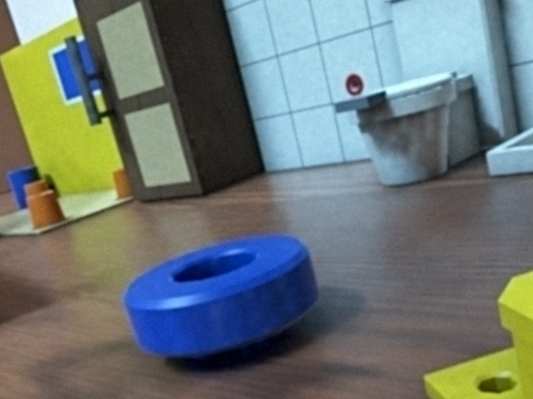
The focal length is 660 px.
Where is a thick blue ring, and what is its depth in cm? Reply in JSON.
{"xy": [197, 315], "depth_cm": 17.9}
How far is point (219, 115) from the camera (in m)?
0.546
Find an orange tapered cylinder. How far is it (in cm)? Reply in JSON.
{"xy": [45, 207], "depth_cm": 58.5}
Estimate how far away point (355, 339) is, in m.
0.188
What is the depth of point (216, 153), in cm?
54.4
